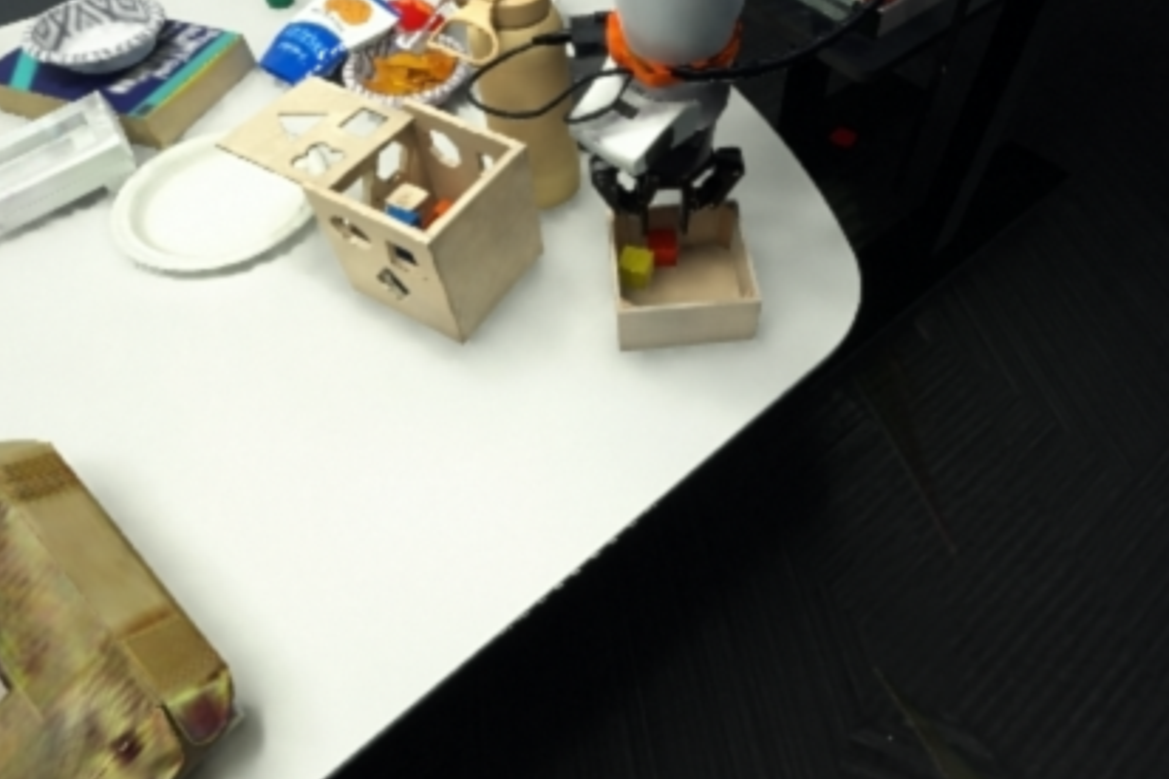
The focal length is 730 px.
the wooden shape sorter physical width:
178 mm
the wooden shape sorter longest dimension:
293 mm
the wooden shape sorter observed depth:
643 mm
the patterned bowl at column 75, row 26 depth (from camera):
899 mm
distance the patterned bowl at column 75, row 26 to the wooden shape sorter at column 485, row 219:
678 mm
the white tray depth (from camera):
754 mm
